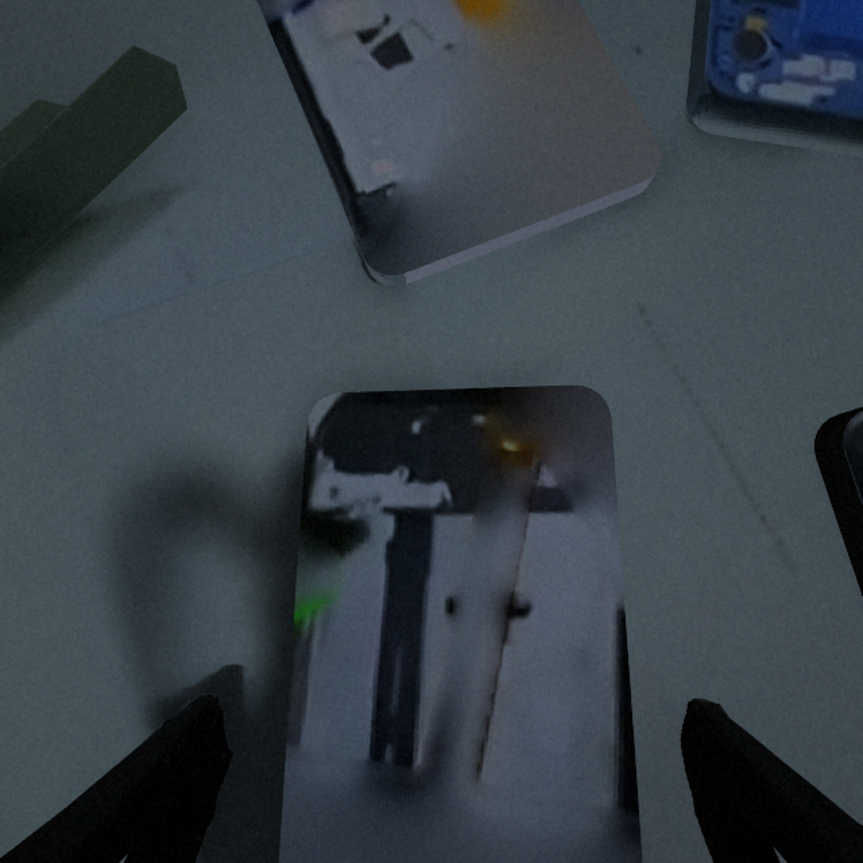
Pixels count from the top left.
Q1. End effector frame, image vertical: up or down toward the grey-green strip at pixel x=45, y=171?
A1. up

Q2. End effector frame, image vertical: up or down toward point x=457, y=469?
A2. up

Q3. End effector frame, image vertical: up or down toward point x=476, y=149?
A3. up

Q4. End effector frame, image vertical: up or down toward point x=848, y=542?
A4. up

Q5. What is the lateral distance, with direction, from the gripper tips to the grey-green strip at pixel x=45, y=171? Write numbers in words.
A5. left by ten centimetres

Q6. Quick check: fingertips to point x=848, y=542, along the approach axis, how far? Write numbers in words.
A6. three centimetres

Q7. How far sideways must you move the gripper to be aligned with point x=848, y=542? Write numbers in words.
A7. right by nine centimetres

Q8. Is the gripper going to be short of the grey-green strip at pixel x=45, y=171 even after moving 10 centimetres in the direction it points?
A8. no

